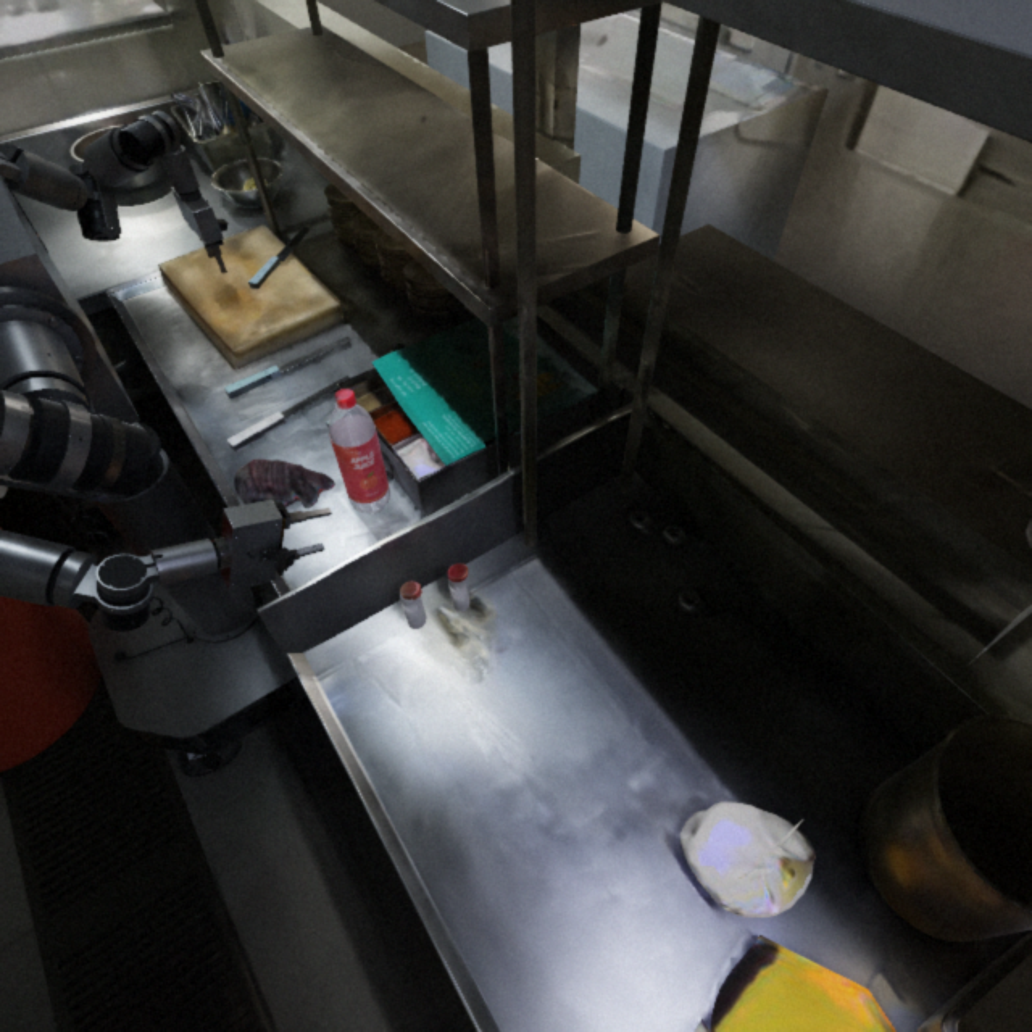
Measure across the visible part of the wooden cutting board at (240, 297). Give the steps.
Physical size ≈ 30.1 cm
Opposite edges: (195, 318), (306, 268)
Apparent size = √((306 − 195)² + (318 − 268)²) = 122 px
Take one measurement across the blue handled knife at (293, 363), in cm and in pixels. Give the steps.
Physical size ≈ 31.3 cm
Opposite edges: (227, 393), (350, 338)
Apparent size = √((350 − 227)² + (393 − 338)²) = 135 px
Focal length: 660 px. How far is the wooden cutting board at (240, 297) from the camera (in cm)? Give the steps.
Distance = focal length × physical size ÷ apparent size = 660 × 30.1 ÷ 122 = 162.8 cm
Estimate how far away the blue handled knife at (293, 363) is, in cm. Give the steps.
Distance = focal length × physical size ÷ apparent size = 660 × 31.3 ÷ 135 = 153.0 cm
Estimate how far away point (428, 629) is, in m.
1.180
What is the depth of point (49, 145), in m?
2.062
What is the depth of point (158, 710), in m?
1.588
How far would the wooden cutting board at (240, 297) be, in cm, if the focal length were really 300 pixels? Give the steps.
Distance = focal length × physical size ÷ apparent size = 300 × 30.1 ÷ 122 = 74.0 cm
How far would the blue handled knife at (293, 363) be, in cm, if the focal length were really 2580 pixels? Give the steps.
Distance = focal length × physical size ÷ apparent size = 2580 × 31.3 ÷ 135 = 598.2 cm
